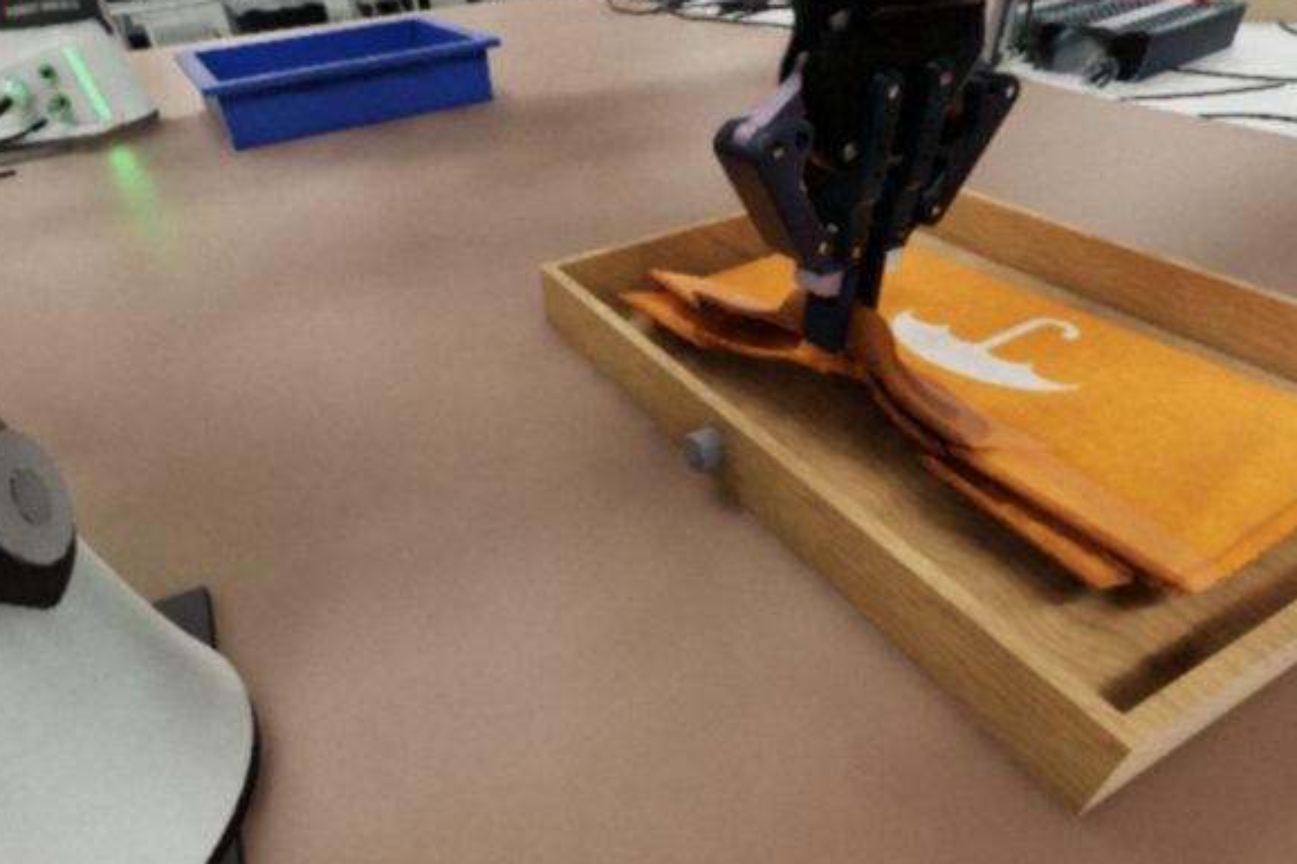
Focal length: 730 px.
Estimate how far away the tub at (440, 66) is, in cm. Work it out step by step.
Real size ≈ 34.0 cm
Edges: (204, 102), (486, 59)
Apparent size = √((486 - 204)² + (102 - 59)²) = 285 px
Depth = focal length × real size / apparent size = 730 × 34.0 / 285 = 87.1 cm
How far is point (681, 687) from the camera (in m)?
0.27
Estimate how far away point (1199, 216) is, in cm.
54.4
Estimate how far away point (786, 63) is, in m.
0.25
